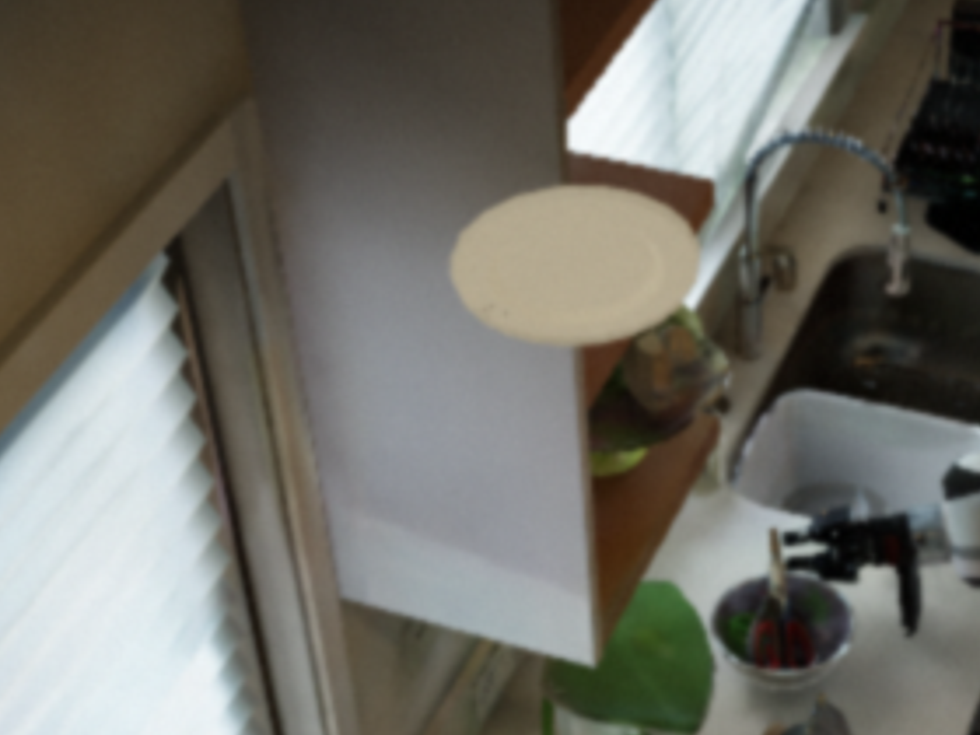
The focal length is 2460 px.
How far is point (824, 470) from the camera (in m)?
3.982
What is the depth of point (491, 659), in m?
3.310
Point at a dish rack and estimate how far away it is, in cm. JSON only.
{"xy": [967, 145], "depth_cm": 428.7}
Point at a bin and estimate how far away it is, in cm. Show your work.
Position in the image: (666, 663)
Opposite edges: (542, 700), (709, 700)
Apparent span = 709 - 542 = 167 px
Real span: about 20.9 cm
Depth = focal length * real span / apparent span = 2460 * 20.9 / 167 = 307.9 cm
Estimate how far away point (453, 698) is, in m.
3.240
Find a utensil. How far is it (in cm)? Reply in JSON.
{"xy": [757, 628], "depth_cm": 338.3}
